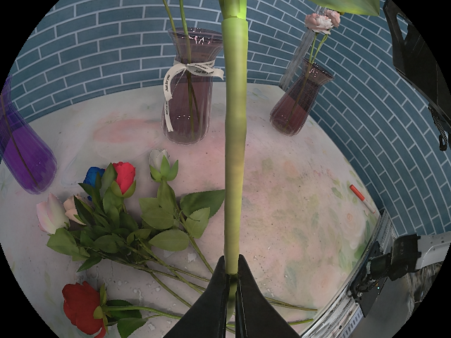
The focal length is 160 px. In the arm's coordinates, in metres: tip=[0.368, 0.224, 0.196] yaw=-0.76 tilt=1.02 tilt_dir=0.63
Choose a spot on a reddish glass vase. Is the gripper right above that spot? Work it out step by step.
Reddish glass vase: pixel (185, 115)
Spot straight below the gripper: (201, 265)
Error right in the picture: about -0.057 m
Error up in the picture: about 0.221 m
Picture right, in the arm's axes = (cos(yaw), sin(yaw)) = (cos(-0.76), sin(-0.76)) = (0.725, -0.689)
Picture up, in the arm's axes = (-sin(yaw), cos(yaw)) = (0.689, 0.725)
Move = error right * picture right + error up * picture up = -0.057 * (0.725, -0.689) + 0.221 * (0.689, 0.725) = (0.111, 0.199) m
Goal = tip + move = (0.368, 0.224) + (0.111, 0.199) = (0.479, 0.423) m
Distance to move = sqrt(0.111^2 + 0.199^2) = 0.228 m
Lined up (within 0.02 m)? 0.228 >= 0.02, so no
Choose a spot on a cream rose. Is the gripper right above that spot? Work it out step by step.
Cream rose: pixel (82, 214)
Spot straight below the gripper: (201, 265)
Error right in the picture: about -0.176 m
Error up in the picture: about 0.033 m
Picture right, in the arm's axes = (cos(yaw), sin(yaw)) = (cos(-0.76), sin(-0.76)) = (0.725, -0.689)
Picture up, in the arm's axes = (-sin(yaw), cos(yaw)) = (0.689, 0.725)
Move = error right * picture right + error up * picture up = -0.176 * (0.725, -0.689) + 0.033 * (0.689, 0.725) = (-0.105, 0.145) m
Goal = tip + move = (0.368, 0.224) + (-0.105, 0.145) = (0.263, 0.369) m
Distance to move = sqrt((-0.105)^2 + 0.145^2) = 0.179 m
Lined up (within 0.02 m)? 0.179 >= 0.02, so no
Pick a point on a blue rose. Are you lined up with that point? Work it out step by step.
Blue rose: pixel (102, 191)
Spot straight below the gripper: (201, 265)
Error right in the picture: about -0.161 m
Error up in the picture: about 0.078 m
Picture right, in the arm's axes = (cos(yaw), sin(yaw)) = (cos(-0.76), sin(-0.76)) = (0.725, -0.689)
Picture up, in the arm's axes = (-sin(yaw), cos(yaw)) = (0.689, 0.725)
Move = error right * picture right + error up * picture up = -0.161 * (0.725, -0.689) + 0.078 * (0.689, 0.725) = (-0.063, 0.167) m
Goal = tip + move = (0.368, 0.224) + (-0.063, 0.167) = (0.305, 0.391) m
Distance to move = sqrt((-0.063)^2 + 0.167^2) = 0.178 m
Lined up (within 0.02 m)? 0.178 >= 0.02, so no
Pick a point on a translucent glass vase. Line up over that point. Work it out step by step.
Translucent glass vase: pixel (294, 110)
Spot straight below the gripper: (201, 265)
Error right in the picture: about 0.191 m
Error up in the picture: about 0.333 m
Picture right, in the arm's axes = (cos(yaw), sin(yaw)) = (cos(-0.76), sin(-0.76)) = (0.725, -0.689)
Picture up, in the arm's axes = (-sin(yaw), cos(yaw)) = (0.689, 0.725)
Move = error right * picture right + error up * picture up = 0.191 * (0.725, -0.689) + 0.333 * (0.689, 0.725) = (0.368, 0.110) m
Goal = tip + move = (0.368, 0.224) + (0.368, 0.110) = (0.736, 0.334) m
Distance to move = sqrt(0.368^2 + 0.110^2) = 0.384 m
Lined up before the move (within 0.02 m)? 0.384 >= 0.02, so no
